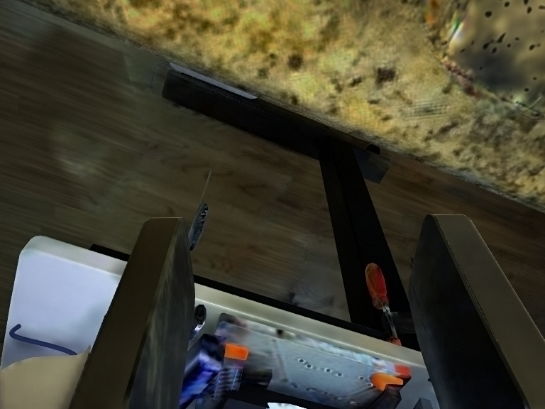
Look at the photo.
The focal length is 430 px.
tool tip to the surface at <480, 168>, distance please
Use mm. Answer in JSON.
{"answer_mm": 262}
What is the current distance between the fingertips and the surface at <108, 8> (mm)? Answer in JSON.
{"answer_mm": 229}
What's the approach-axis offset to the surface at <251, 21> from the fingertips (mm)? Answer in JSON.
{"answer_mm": 205}
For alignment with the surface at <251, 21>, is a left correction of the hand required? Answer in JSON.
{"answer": true}
